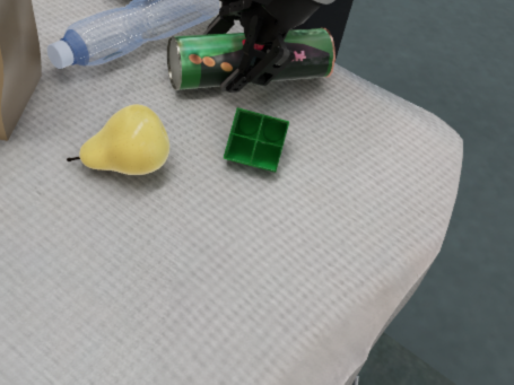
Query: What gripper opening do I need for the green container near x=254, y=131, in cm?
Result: 5.8 centimetres
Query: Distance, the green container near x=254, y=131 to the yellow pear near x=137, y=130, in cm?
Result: 15.0 centimetres
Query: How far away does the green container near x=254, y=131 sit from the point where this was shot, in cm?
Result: 80.3 centimetres
